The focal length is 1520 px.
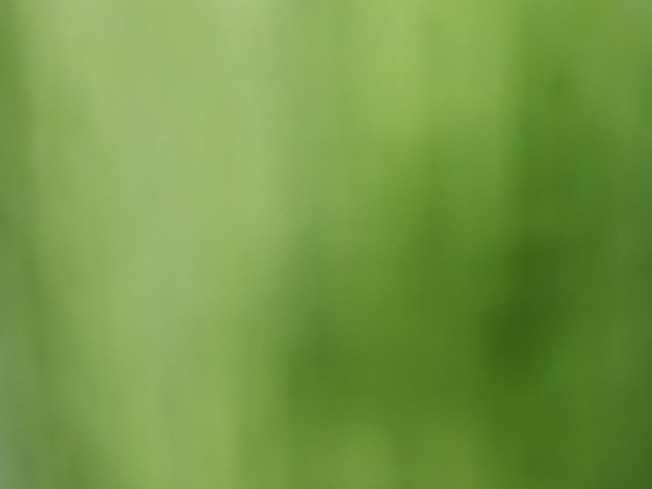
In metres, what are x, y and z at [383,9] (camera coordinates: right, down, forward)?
(0.003, -0.012, 0.077)

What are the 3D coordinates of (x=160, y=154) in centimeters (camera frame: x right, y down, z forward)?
(-0.9, -0.5, 8.2)

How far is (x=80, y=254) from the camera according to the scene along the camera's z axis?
3.39 inches

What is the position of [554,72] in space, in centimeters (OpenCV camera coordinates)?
(1.2, -0.9, 7.8)

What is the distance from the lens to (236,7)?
7.8cm

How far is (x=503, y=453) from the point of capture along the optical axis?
8.4 cm

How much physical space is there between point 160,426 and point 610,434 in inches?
1.01

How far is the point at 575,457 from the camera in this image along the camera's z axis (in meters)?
0.085

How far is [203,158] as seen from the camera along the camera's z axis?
0.265ft

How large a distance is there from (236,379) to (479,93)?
21mm

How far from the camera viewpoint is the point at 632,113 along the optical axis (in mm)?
80

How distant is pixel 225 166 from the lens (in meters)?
0.081

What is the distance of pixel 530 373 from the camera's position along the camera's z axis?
8.3 cm

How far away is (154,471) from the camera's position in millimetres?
88
